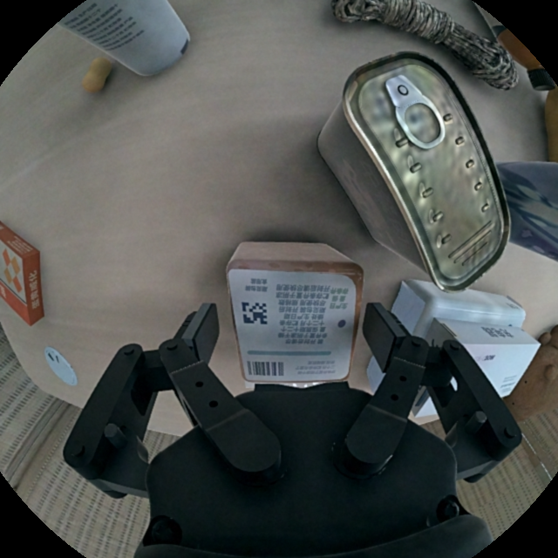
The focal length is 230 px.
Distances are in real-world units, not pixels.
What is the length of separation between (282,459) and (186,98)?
0.196m

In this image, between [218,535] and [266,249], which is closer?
[218,535]

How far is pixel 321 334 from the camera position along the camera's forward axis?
0.121 meters

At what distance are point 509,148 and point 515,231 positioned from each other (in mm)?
137

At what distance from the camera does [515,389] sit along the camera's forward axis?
0.184 metres

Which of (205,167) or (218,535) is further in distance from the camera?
(205,167)

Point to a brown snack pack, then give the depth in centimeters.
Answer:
(289, 291), 11.2 centimeters

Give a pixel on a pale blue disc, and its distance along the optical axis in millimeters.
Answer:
(56, 365), 214 millimeters

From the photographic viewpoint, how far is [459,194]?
0.230 feet

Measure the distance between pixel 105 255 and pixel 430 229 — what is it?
222 millimetres

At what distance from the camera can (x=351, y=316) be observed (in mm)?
117

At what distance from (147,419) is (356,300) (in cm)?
11.1

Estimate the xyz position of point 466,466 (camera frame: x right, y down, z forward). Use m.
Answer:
(0.054, 0.054, 0.036)

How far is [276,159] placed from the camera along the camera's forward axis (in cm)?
13.8

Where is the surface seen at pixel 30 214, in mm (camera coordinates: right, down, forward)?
(-268, -70, 142)

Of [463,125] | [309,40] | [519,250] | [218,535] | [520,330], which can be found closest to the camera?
[218,535]

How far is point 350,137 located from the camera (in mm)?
75

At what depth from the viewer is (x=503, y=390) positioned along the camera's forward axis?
0.395 feet

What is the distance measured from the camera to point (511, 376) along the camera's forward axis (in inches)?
4.51

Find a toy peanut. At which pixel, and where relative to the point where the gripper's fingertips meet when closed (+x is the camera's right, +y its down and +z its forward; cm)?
(93,89), offset (-15.4, -17.0, -3.8)
